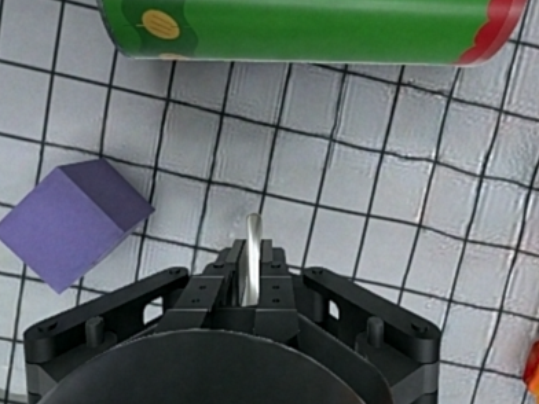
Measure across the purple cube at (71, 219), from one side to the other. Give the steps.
Physical span: about 5.4 cm
Edge pixels: (37, 184), (107, 255)
Span in pixels = sqrt((107 - 37)^2 + (255 - 184)^2) = 100 px
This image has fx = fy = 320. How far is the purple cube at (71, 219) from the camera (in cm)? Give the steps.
Depth = focal length * physical span / span in pixels = 320 * 5.4 / 100 = 17.3 cm
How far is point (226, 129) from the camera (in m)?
0.221
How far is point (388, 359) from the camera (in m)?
0.095
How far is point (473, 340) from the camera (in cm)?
24.2
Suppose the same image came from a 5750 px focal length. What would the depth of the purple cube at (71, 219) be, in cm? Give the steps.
Depth = focal length * physical span / span in pixels = 5750 * 5.4 / 100 = 310.5 cm
